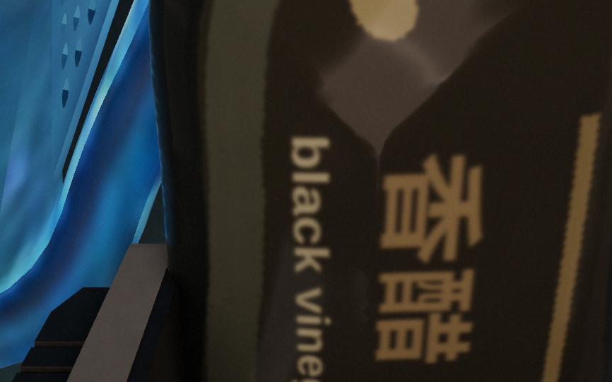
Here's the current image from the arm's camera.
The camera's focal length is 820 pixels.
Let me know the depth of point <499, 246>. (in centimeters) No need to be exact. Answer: roughly 7 cm
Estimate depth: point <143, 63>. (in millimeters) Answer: roughly 109 mm
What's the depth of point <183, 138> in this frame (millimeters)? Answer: roughly 76 mm
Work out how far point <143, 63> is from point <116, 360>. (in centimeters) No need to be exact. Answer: roughly 5 cm
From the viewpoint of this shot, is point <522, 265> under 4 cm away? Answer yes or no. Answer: no
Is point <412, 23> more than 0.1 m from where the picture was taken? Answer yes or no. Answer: no
